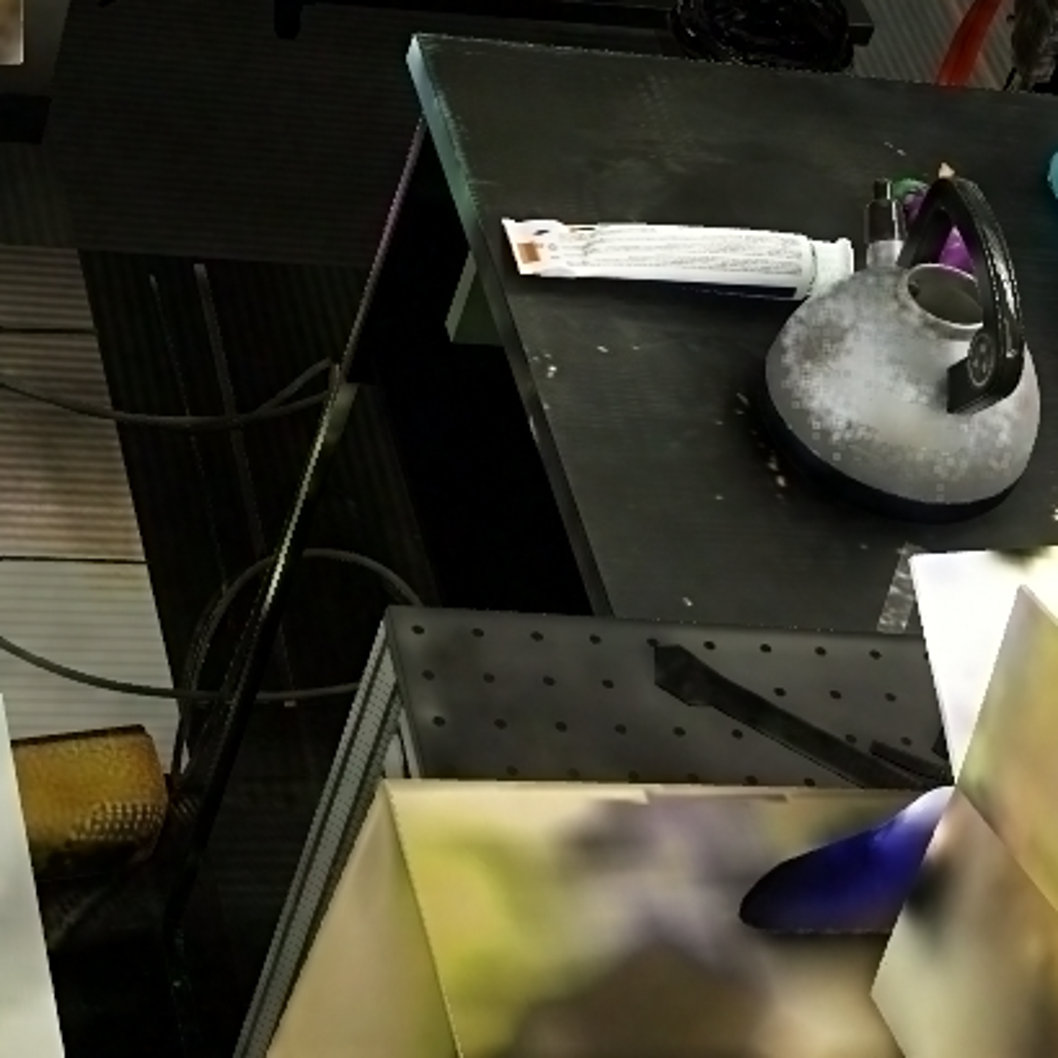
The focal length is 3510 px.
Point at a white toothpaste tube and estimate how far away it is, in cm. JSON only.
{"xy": [647, 257], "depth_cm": 175.9}
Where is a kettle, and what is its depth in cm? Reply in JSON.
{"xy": [844, 391], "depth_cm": 167.3}
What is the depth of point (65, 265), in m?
2.819
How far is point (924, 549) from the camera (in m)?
1.693
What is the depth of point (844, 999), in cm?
112.8
